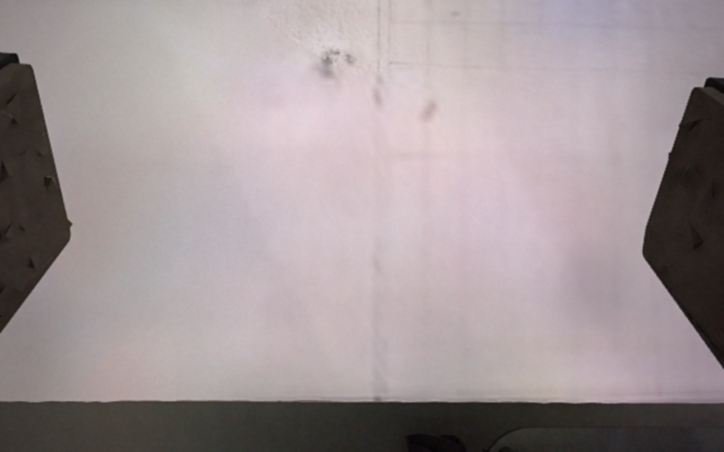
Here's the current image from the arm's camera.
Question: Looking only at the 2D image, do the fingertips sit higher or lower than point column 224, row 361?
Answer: higher

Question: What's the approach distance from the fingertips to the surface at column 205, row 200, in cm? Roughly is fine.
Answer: 20 cm

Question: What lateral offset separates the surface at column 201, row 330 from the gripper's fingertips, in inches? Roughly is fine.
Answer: left: 3 in

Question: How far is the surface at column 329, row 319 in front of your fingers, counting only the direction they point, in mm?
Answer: 172 mm

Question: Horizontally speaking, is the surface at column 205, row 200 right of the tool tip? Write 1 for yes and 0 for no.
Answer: 0

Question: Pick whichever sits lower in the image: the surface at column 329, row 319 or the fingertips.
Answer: the surface at column 329, row 319

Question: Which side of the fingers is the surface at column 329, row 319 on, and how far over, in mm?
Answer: left: 15 mm

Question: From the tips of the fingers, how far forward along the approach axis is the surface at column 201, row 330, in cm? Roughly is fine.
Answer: 17 cm

